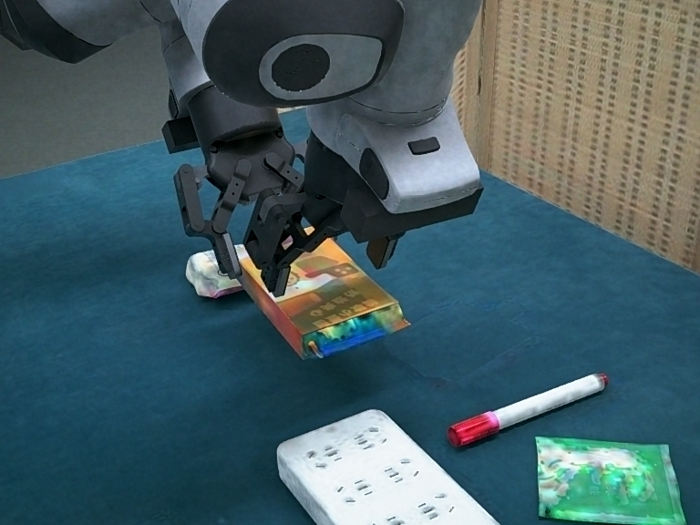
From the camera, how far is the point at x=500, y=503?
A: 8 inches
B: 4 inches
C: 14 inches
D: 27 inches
D
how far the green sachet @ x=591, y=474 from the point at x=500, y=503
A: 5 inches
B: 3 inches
B
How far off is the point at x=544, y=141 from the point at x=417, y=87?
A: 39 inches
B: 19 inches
A
